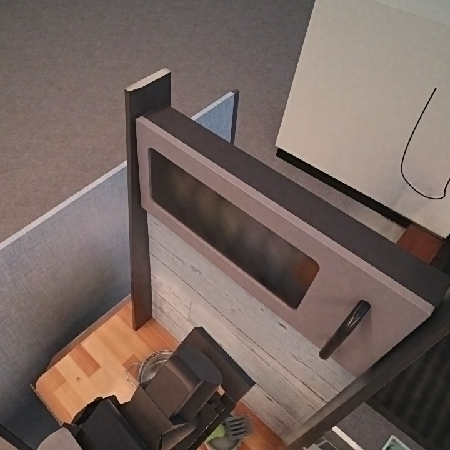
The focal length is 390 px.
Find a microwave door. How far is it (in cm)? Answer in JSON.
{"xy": [357, 320], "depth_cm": 31.3}
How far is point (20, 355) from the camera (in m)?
0.805
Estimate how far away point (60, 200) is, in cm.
169.1
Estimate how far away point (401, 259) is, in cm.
31.3
